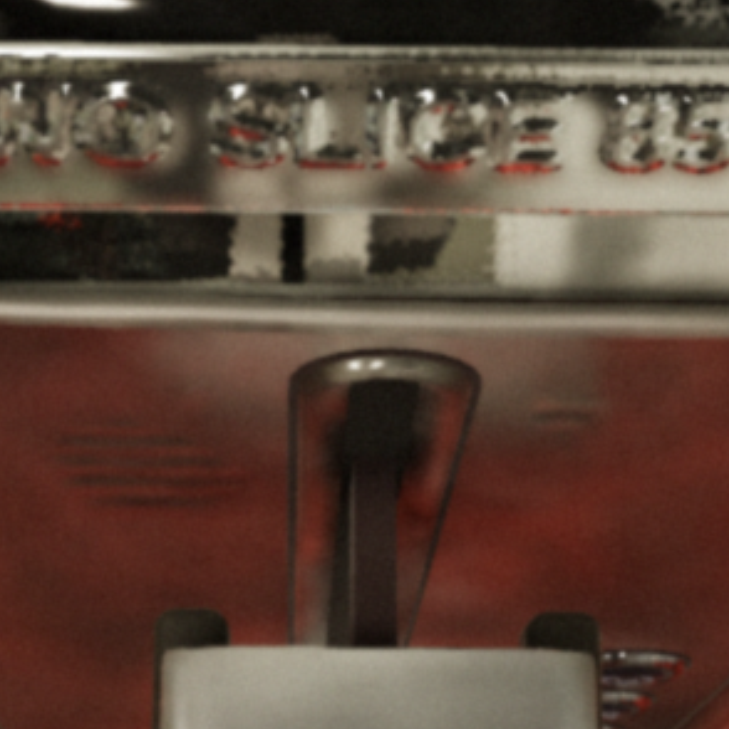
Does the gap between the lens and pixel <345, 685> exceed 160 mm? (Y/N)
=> N
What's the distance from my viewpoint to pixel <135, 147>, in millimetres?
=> about 88 mm
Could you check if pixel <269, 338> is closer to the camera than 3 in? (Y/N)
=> N
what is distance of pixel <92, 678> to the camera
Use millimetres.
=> about 187 mm
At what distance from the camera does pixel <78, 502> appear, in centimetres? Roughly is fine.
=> about 13 cm
